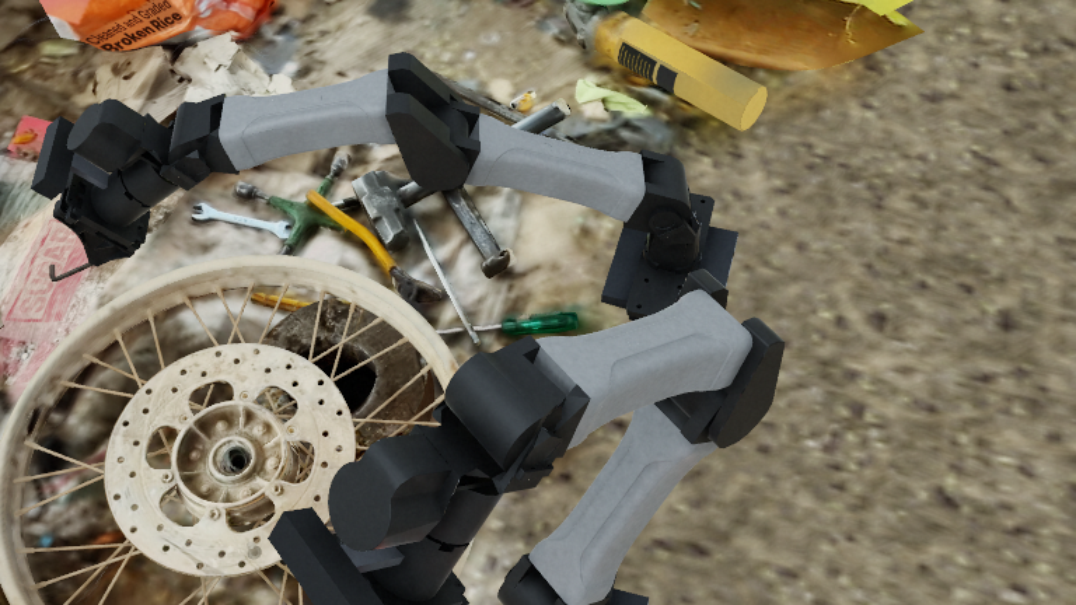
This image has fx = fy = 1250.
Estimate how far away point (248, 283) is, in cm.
138.5
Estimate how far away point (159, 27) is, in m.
1.741
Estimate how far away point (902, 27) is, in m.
1.802
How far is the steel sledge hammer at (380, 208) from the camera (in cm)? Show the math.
Real size ≈ 10.5 cm
Endpoints: (364, 175), (400, 249)
Size in pixels = √((400 − 364)² + (249 − 175)²) = 82 px
Distance from the camera = focal length × real size ÷ size in pixels = 1250 × 10.5 ÷ 82 = 160.1 cm
